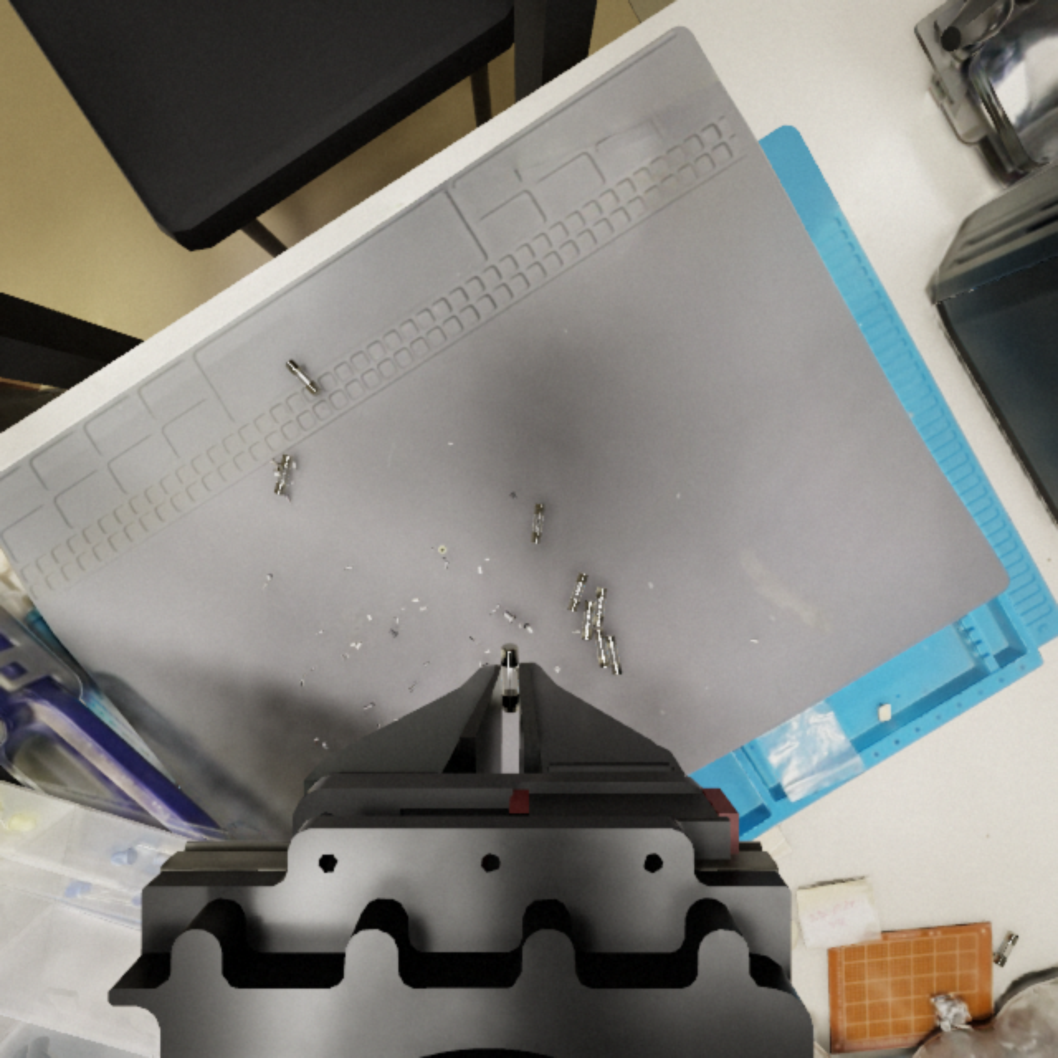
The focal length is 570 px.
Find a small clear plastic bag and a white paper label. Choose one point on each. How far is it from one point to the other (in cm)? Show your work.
Small clear plastic bag: pixel (804, 761), depth ≈ 28.7 cm
White paper label: pixel (843, 901), depth ≈ 30.4 cm
Gap in the image plane ≈ 8.8 cm
Depth gap = 30.4 − 28.7 = 1.7 cm
Distance = √(gap in the image plane² + depth gap²) = √(8.8² + 1.7²) = 9.0 cm
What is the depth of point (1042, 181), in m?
0.227
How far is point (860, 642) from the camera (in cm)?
27.7
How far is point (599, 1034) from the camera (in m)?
0.064
